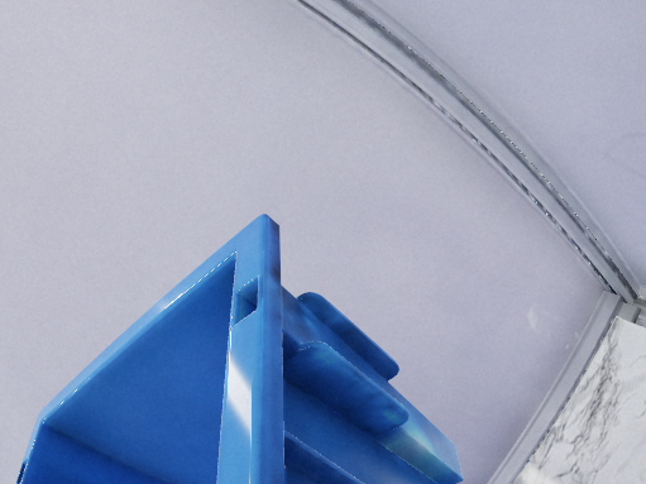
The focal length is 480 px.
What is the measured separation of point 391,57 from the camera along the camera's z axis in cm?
36.3

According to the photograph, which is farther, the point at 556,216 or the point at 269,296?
the point at 556,216

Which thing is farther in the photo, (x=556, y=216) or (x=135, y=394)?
(x=556, y=216)

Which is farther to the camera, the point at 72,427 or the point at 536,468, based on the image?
the point at 536,468

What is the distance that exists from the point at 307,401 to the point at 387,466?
3.9cm

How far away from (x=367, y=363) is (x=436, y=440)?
46mm

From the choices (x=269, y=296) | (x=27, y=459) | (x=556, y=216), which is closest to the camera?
(x=269, y=296)

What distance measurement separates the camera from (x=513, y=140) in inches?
16.27

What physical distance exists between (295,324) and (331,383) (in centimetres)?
1.8

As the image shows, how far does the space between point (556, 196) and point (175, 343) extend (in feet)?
1.400

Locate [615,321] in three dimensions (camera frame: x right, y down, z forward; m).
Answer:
(0.346, 0.078, 0.485)

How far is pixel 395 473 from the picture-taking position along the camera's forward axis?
0.132 metres

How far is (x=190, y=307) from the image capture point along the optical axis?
14.3cm

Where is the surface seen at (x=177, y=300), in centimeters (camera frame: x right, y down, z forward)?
(-4.5, 1.7, 14.1)

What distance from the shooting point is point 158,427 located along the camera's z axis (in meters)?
0.177

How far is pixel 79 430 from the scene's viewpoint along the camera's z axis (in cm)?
17.7

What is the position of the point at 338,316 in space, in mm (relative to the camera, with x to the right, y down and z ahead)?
(4, 20, 126)

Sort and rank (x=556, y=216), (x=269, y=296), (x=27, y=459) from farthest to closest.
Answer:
1. (x=556, y=216)
2. (x=27, y=459)
3. (x=269, y=296)

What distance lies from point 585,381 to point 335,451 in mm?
483

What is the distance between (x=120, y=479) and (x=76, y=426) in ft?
0.115

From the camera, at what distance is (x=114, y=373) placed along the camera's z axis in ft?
0.516

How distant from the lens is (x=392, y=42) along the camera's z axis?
1.216ft

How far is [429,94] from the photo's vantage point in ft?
1.266
